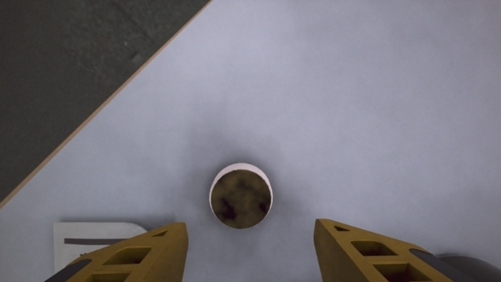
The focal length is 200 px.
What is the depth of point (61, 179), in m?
0.118
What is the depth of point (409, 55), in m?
0.122
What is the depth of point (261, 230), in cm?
12.4
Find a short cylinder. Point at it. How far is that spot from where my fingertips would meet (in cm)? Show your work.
Where the fingertips would meet: at (251, 227), depth ≈ 9.1 cm
Short cylinder: at (248, 203), depth ≈ 10.9 cm
Ahead = object depth - fingertip depth = 10.9 - 9.1 = 1.8 cm
Right of the fingertips ≈ -0.2 cm
Down from the fingertips ≈ -0.6 cm
Distance = sqrt(ahead^2 + right^2 + down^2) = sqrt(1.8^2 + (-0.2)^2 + (-0.6)^2) = 1.9 cm
